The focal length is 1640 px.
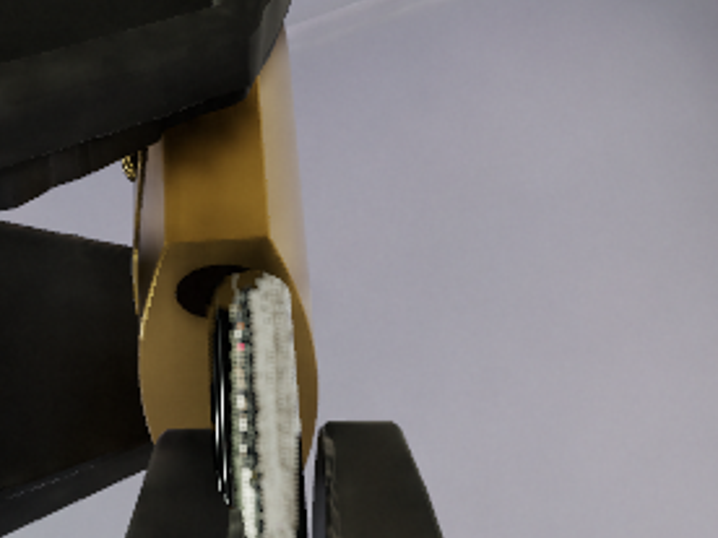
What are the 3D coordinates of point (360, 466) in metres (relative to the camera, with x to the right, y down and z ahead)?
(0.000, 0.012, 0.100)

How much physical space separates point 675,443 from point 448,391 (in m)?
0.10

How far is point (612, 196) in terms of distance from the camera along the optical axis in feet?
2.40

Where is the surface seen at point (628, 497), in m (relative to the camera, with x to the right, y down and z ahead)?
(0.103, 0.088, 0.644)

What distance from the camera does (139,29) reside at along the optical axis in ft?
0.34

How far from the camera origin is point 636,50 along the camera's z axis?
77.9cm

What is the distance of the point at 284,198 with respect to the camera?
11.1cm

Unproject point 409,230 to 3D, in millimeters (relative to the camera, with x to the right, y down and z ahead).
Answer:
(23, -18, 753)

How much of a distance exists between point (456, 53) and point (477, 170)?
0.08 meters

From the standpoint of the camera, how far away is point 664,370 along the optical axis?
67.3cm

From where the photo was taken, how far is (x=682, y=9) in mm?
786

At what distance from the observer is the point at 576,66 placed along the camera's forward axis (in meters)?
0.78

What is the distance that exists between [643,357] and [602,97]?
0.476 feet

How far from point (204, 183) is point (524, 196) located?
646 millimetres

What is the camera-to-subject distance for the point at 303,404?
120 millimetres

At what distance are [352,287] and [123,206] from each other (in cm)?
14.0

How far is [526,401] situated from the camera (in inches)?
26.84
